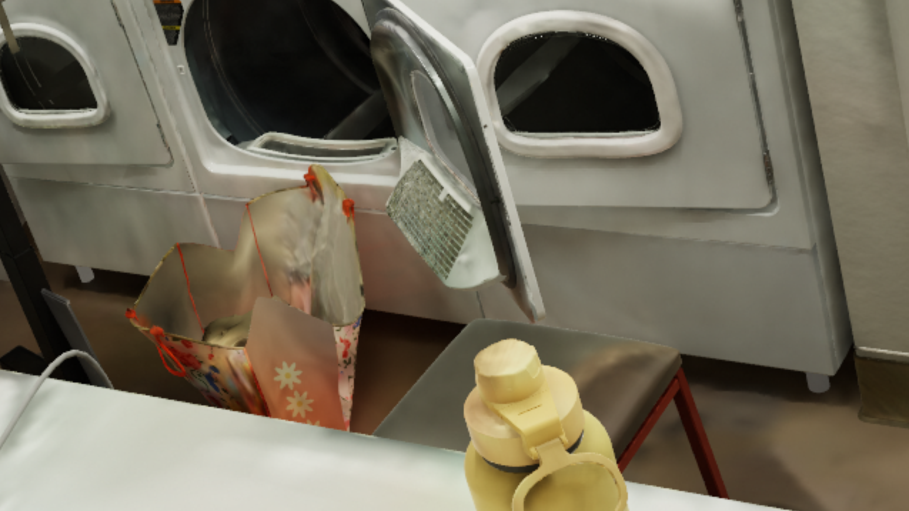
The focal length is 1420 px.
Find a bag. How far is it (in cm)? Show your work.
Location: (176, 301)
Edge pixels: (151, 274), (365, 301)
Apparent size = √((365 - 151)² + (301 - 274)²) = 216 px
Actual size ≈ 44.5 cm
Depth = focal length · actual size / apparent size = 1420 · 44.5 / 216 = 292.5 cm
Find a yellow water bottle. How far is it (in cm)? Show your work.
Location: (513, 361)
Edge pixels: (468, 428), (604, 428)
Apparent size = 604 - 468 = 136 px
Actual size ≈ 8.7 cm
Depth = focal length · actual size / apparent size = 1420 · 8.7 / 136 = 90.8 cm
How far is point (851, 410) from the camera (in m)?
2.441
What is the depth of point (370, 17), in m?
2.584
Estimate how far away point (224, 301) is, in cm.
309.1
